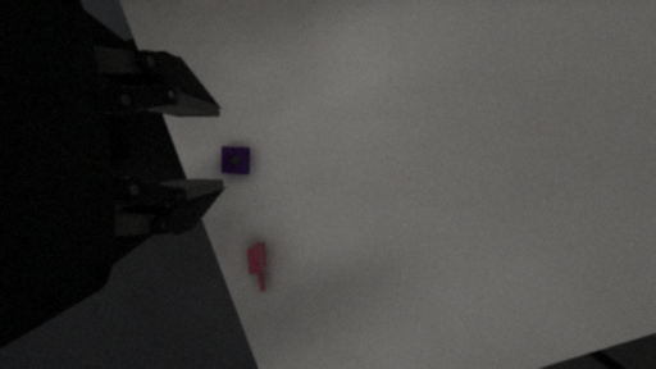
distance between the point at (273,303) and the purple square block seen at (244,165) (cm)	11.9
distance from camera to the dark pink block seen at (255,253) (cm)	19.2
measured distance the dark pink block seen at (255,253) to the point at (305,41) (cm)	17.2
the point at (305,317) → the point at (105,299) length (cm)	133.9
depth reading for the point at (305,317) (cm)	21.2
